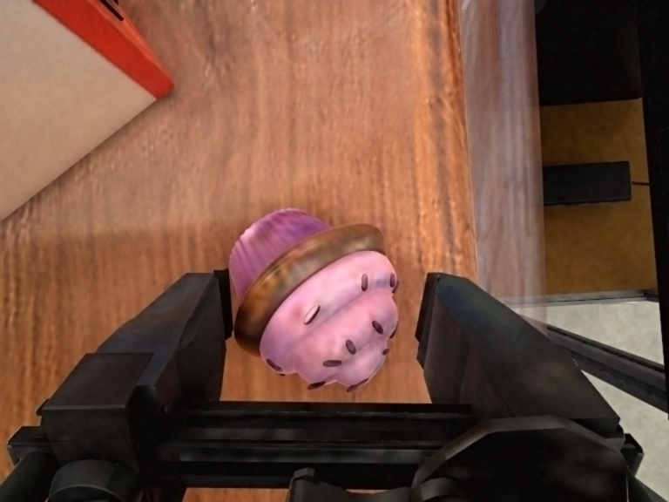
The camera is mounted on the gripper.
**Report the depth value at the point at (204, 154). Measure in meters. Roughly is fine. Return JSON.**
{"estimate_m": 0.14}

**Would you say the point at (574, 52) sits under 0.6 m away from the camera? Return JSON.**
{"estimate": true}

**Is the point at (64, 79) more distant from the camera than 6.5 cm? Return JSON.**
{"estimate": true}

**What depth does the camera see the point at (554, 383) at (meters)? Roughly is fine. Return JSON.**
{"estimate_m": 0.06}

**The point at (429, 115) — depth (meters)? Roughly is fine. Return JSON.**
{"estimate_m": 0.14}

